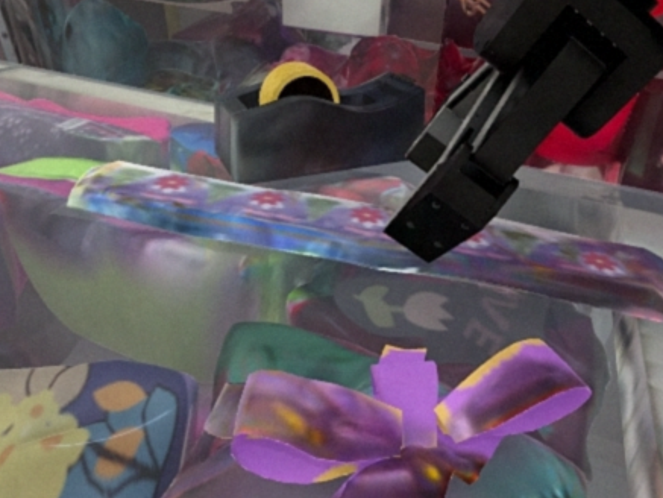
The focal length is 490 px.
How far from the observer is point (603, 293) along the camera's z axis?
8.69 inches

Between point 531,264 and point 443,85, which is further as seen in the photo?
point 443,85

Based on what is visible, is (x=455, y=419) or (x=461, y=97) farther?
(x=461, y=97)

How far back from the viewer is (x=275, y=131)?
0.31 meters

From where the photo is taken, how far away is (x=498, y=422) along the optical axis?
12.4 centimetres

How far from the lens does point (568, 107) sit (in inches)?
6.48

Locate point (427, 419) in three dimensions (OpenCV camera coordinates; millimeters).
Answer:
(27, 47, 133)

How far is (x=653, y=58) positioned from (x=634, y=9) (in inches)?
0.69

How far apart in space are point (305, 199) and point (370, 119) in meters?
0.09

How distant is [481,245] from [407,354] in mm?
86

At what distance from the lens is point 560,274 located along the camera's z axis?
0.23 meters

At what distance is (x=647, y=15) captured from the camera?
162 millimetres

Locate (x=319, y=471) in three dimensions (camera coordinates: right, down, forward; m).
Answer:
(-0.002, 0.063, 0.139)

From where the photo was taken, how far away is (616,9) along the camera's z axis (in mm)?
158

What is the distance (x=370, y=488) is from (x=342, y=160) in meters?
0.26

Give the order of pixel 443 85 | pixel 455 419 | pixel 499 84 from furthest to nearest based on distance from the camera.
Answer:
1. pixel 443 85
2. pixel 499 84
3. pixel 455 419

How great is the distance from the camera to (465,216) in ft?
0.61
